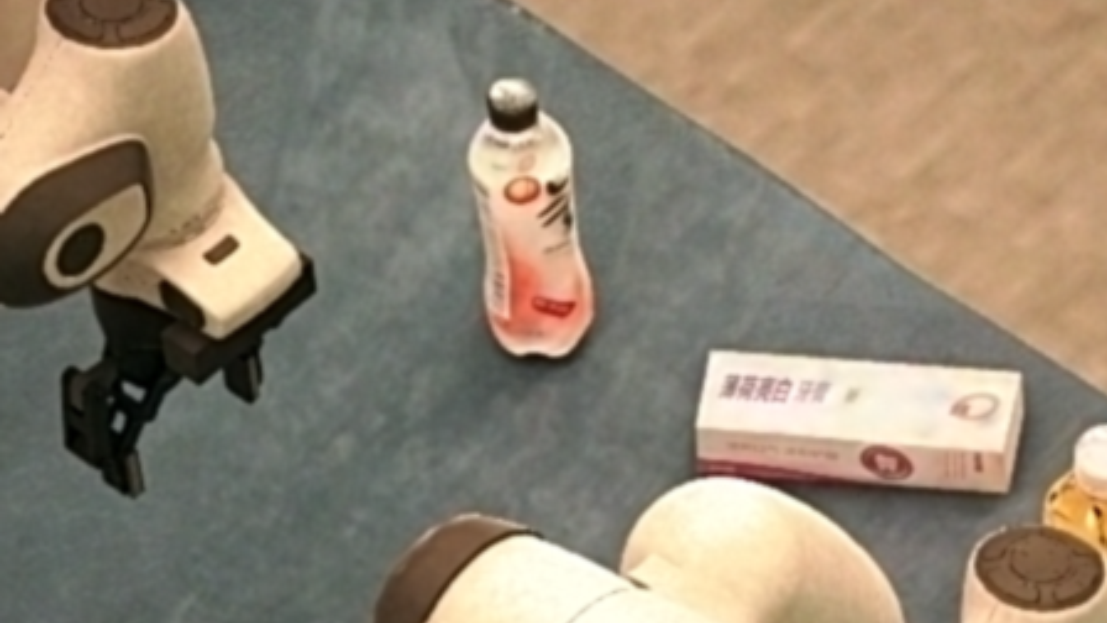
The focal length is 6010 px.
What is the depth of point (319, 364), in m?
3.785
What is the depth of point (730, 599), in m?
2.805
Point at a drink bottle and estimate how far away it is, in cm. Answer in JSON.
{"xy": [512, 174], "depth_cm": 364.2}
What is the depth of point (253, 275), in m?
3.182
